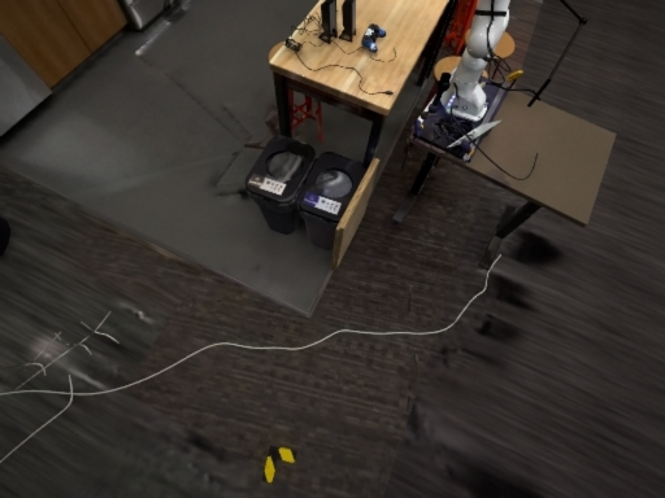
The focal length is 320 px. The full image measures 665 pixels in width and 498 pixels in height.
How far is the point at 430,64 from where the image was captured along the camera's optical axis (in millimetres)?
2715

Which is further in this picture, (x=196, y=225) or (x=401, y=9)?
(x=196, y=225)

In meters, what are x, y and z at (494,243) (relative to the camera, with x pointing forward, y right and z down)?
(2.123, 1.066, -0.039)

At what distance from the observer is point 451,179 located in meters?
2.458

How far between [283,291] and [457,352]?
3.706 feet

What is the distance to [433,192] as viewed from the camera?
2.402 metres

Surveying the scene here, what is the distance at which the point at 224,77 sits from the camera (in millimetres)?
2761

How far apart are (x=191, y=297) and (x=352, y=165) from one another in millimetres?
1267

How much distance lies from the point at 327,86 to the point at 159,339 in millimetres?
1666

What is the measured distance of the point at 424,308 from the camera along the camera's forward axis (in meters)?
2.047

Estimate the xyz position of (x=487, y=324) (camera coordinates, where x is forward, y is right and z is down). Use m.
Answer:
(2.025, 0.976, 0.478)

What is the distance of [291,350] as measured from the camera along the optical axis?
1901 millimetres

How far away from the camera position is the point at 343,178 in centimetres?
182.7

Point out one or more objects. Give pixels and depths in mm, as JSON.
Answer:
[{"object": "bin", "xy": [279, 218], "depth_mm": 1958}, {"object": "light brown panel", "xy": [339, 235], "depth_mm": 1646}]

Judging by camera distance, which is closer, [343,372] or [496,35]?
[496,35]

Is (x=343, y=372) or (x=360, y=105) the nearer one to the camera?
(x=360, y=105)

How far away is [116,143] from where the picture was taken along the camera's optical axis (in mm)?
2427

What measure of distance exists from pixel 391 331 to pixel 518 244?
44.41 inches
